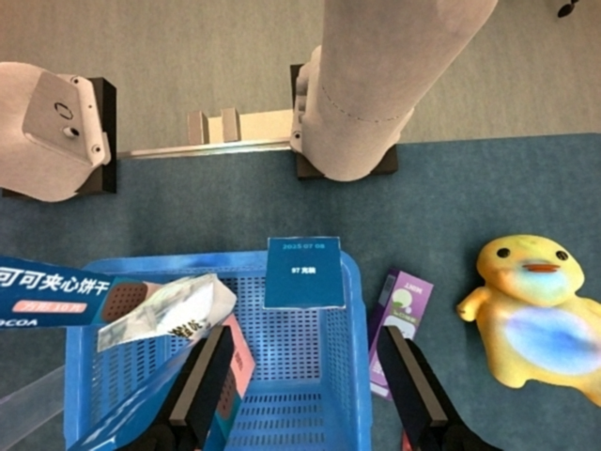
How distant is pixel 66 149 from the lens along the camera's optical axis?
28.7 centimetres

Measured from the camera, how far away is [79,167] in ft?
0.998

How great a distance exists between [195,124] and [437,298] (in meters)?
0.563

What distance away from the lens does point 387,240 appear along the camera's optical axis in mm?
333

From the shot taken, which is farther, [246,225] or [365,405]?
[246,225]

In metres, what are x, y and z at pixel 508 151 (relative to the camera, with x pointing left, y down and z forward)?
(-0.376, -0.133, 0.342)

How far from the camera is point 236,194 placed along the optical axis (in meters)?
0.342

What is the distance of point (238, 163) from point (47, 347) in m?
0.457

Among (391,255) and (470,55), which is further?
(470,55)

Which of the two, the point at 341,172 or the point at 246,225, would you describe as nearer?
the point at 341,172

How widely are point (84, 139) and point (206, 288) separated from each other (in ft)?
1.129

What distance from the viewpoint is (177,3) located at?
3.910 feet

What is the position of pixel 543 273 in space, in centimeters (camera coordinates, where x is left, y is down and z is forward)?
(-28.9, 5.8, 22.6)

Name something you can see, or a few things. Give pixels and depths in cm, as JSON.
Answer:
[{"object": "yellow plush toy", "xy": [561, 329], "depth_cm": 22.0}, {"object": "blue basket", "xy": [338, 425], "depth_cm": 25.2}, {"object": "white snack bag", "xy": [174, 317], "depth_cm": 21.4}, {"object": "cookie box", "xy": [314, 265], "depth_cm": 13.1}]

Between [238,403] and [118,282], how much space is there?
207 millimetres

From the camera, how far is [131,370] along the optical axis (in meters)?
0.275

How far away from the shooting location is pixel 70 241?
340mm

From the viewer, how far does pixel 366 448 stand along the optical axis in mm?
212
